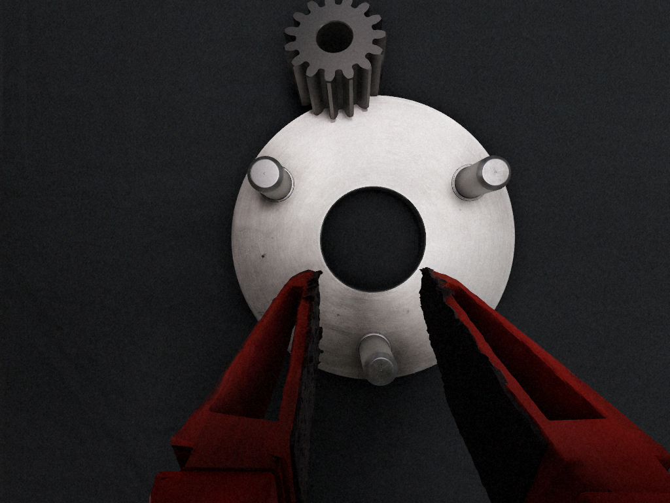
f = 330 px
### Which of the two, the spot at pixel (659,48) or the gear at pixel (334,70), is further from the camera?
The spot at pixel (659,48).

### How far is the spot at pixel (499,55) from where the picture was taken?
Approximately 164 millimeters.

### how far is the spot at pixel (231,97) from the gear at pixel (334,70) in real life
Approximately 62 millimeters.

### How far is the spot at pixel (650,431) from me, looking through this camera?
Approximately 172 millimeters.

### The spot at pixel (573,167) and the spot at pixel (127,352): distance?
Approximately 245 millimeters.

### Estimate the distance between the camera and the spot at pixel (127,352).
Approximately 171 millimeters.

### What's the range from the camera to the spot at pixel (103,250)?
Approximately 168 millimeters.

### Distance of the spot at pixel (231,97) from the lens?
Approximately 165 millimeters.

